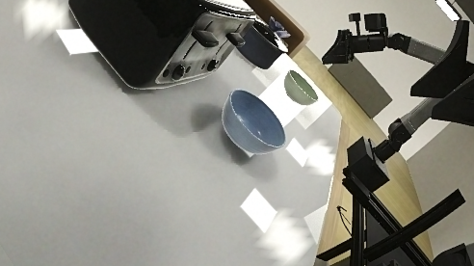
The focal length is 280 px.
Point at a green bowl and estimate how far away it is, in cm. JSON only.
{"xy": [295, 89], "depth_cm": 79.2}
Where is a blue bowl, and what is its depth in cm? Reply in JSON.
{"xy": [254, 117], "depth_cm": 55.1}
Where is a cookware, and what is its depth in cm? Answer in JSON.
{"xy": [264, 32], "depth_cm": 80.4}
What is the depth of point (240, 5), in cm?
48.7
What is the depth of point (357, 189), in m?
0.793
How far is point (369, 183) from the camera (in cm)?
81.9
